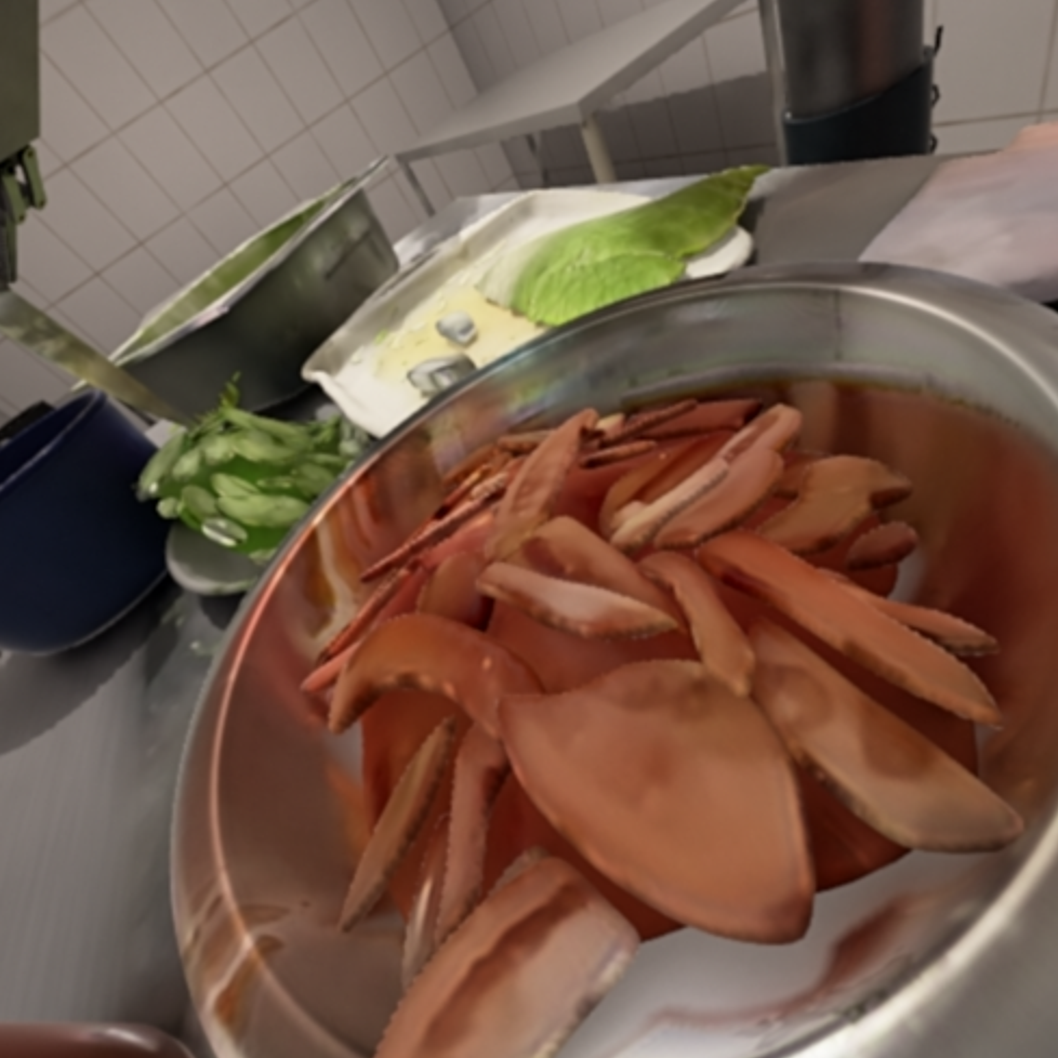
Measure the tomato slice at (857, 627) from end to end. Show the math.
Real span ≈ 6.2 cm
Endpoints: (709, 540), (999, 710)
Span in pixels = √((999 - 709)² + (710 - 540)²) = 336 px
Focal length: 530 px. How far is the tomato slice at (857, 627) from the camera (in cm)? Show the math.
Distance = focal length × real span / span in pixels = 530 × 6.2 / 336 = 9.8 cm
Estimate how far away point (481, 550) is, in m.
0.16
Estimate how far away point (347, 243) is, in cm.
54.3
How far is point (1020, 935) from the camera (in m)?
0.07
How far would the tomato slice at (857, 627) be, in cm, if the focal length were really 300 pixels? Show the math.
Distance = focal length × real span / span in pixels = 300 × 6.2 / 336 = 5.5 cm
